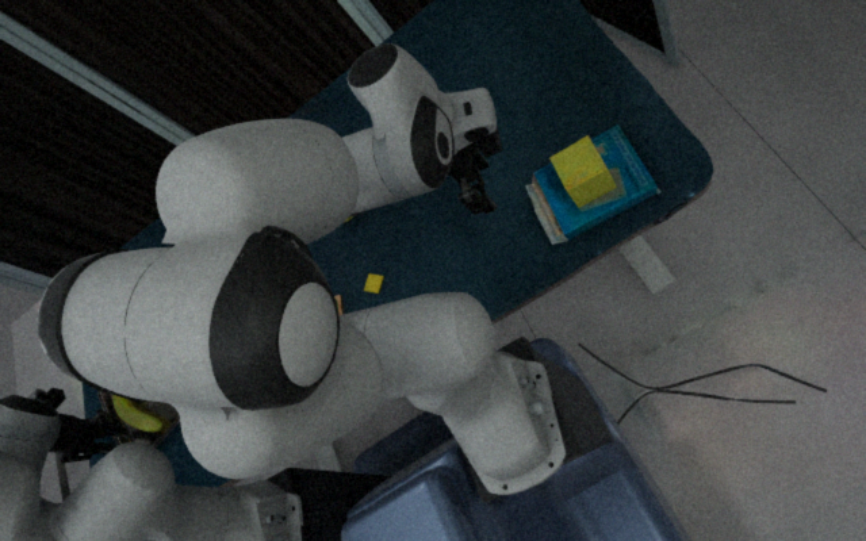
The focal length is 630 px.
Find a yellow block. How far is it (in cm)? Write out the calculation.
Location: (586, 173)
Edge pixels: (568, 146), (597, 197)
Apparent span = √((597 − 568)² + (197 − 146)²) = 59 px
Physical span ≈ 9.5 cm
Depth = focal length × physical span / apparent span = 630 × 9.5 / 59 = 101.4 cm
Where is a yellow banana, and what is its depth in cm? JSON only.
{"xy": [138, 419], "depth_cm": 134.9}
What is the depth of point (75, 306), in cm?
42.1
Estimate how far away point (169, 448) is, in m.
1.330
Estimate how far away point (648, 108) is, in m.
1.078
